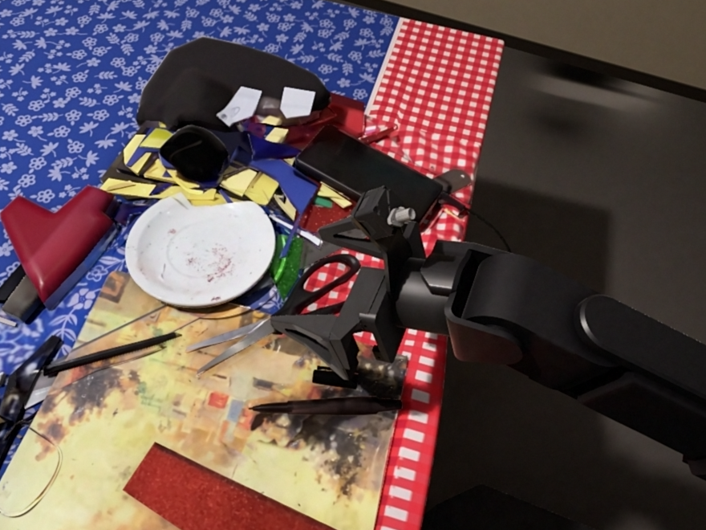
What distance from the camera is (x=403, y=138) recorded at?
2.355ft

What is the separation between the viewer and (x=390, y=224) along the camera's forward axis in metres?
0.378

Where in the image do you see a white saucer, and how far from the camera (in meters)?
(220, 242), 0.600 meters

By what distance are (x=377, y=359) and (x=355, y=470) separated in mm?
111

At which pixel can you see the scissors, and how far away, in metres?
(306, 299), 0.568 metres

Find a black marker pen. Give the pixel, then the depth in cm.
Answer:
(318, 406), 49.9 cm

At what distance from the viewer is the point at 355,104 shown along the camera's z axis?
739mm

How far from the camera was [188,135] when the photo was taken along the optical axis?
626 millimetres

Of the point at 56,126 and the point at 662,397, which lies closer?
the point at 662,397

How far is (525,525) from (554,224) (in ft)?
3.036

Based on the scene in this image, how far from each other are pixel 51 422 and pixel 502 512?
0.757m

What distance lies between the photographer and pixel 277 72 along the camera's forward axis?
2.226 feet

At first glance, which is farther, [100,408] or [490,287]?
[100,408]

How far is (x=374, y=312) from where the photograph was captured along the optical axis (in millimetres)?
410

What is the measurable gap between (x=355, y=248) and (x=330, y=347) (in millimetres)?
135

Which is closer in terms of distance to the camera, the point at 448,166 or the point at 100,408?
the point at 100,408

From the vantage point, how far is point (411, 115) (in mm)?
742

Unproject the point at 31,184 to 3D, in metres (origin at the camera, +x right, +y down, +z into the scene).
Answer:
(-0.366, -0.092, 0.629)

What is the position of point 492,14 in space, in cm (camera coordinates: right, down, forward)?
(46.8, -84.1, 197.8)

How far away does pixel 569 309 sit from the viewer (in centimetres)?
40.2
